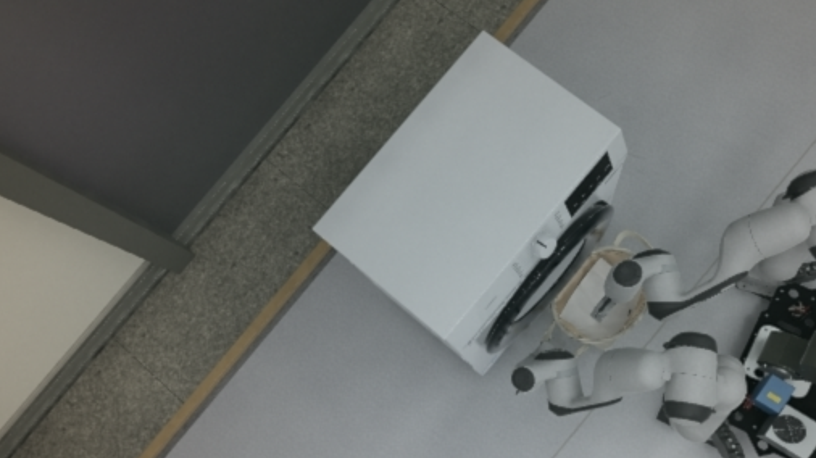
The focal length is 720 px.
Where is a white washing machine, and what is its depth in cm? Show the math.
Location: (500, 239)
Edge pixels: (398, 304), (577, 97)
Span in the image = √((577 − 398)² + (304 − 97)²) = 274 px
True span ≈ 61.5 cm
Depth = focal length × true span / span in the image = 720 × 61.5 / 274 = 161.6 cm
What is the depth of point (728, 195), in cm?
237.3
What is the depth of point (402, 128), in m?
1.660
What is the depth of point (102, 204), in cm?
195.3
